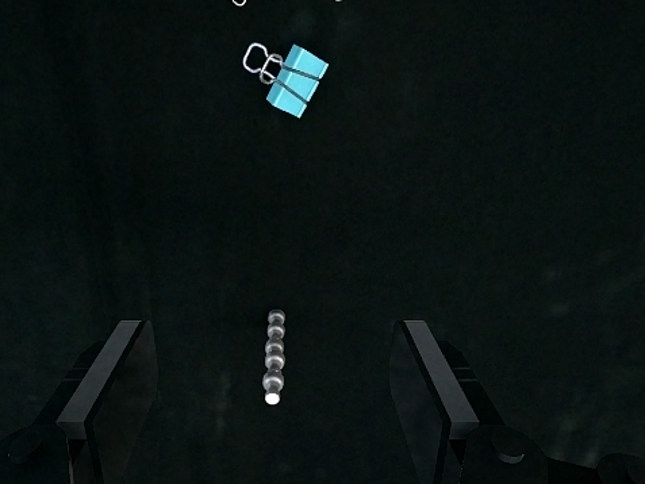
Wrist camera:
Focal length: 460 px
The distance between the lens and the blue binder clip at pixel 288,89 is 9.2 inches.
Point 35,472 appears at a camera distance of 2.7 inches.
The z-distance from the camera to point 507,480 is 2.9 inches.
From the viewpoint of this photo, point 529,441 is 3.2 inches away.
